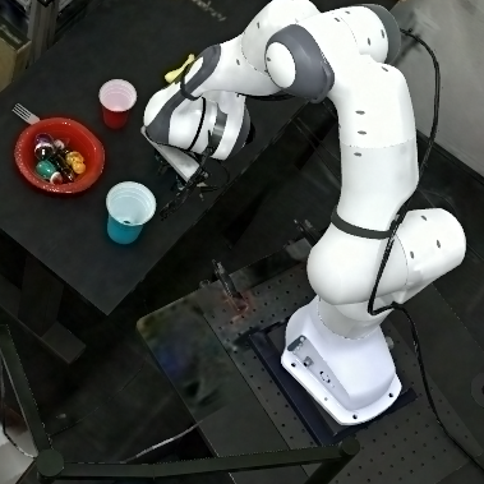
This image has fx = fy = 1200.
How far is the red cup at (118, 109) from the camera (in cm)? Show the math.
Actual size ≈ 10.8 cm
Opposite edges: (118, 79), (118, 128)
Size in the image = 128 − 79 = 49 px
Depth = focal length × actual size ÷ size in the image = 1200 × 10.8 ÷ 49 = 264.5 cm
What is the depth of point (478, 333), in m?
3.248
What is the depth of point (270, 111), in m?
2.635
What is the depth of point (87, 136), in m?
2.478
